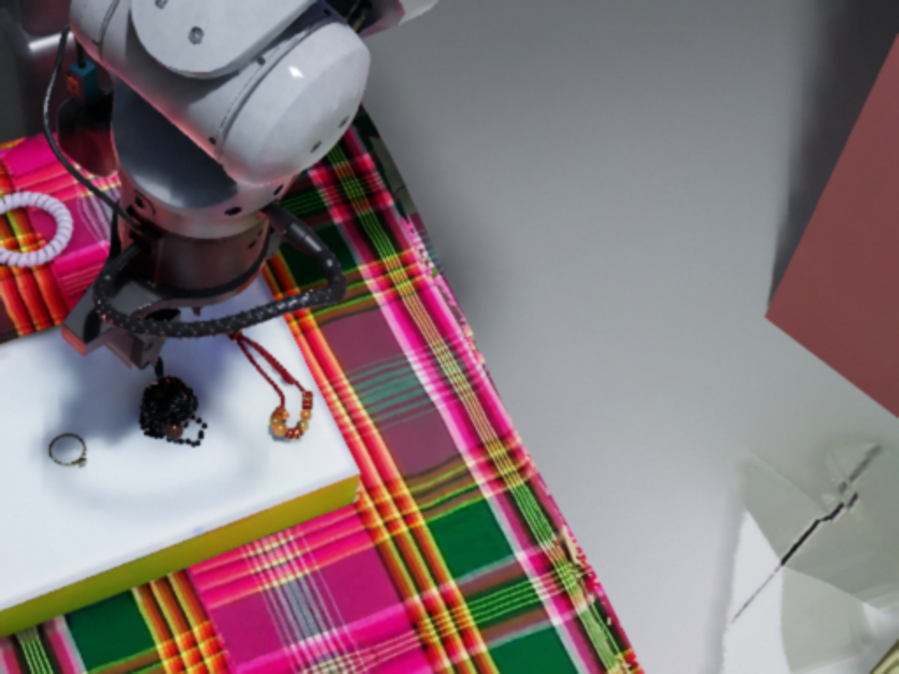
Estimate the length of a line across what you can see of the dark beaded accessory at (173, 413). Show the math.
Actual size: about 3.5 cm
Edge pixels: (166, 442), (182, 379)
Size in the image = sqrt((182 - 166)^2 + (442 - 379)^2) = 65 px
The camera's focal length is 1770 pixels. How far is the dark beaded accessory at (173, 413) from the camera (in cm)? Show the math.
Distance = focal length * actual size / size in the image = 1770 * 3.5 / 65 = 95.3 cm
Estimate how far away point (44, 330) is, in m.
0.995
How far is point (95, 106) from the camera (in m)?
0.808
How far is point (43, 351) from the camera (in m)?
0.987
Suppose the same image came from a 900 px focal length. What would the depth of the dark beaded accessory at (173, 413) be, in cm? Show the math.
Distance = focal length * actual size / size in the image = 900 * 3.5 / 65 = 48.5 cm
